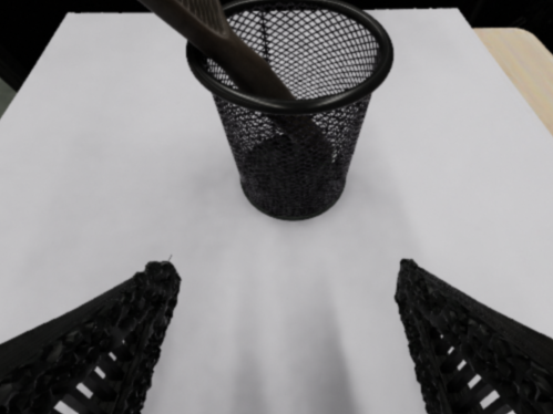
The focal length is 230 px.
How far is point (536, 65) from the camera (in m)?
0.303
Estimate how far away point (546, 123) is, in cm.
25.7
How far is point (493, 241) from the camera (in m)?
0.169
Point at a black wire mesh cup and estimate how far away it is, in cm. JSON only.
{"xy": [382, 64], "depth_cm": 9.6}
